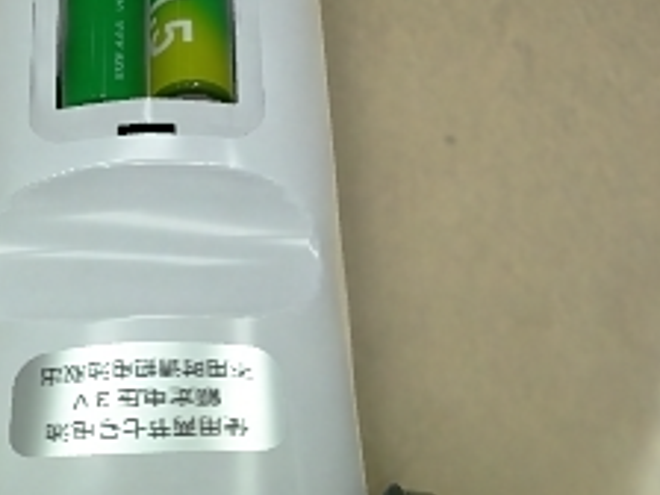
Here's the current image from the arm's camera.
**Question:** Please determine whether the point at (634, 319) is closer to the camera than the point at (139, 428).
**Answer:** no

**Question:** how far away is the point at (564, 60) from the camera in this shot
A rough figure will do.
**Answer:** roughly 19cm

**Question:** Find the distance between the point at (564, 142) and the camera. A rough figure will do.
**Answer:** roughly 19cm

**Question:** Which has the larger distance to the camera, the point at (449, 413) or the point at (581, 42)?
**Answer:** the point at (581, 42)

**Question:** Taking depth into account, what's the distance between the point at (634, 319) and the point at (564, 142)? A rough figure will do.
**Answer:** roughly 3cm

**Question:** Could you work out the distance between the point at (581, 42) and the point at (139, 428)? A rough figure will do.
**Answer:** roughly 9cm

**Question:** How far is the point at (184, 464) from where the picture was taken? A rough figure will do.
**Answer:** roughly 13cm

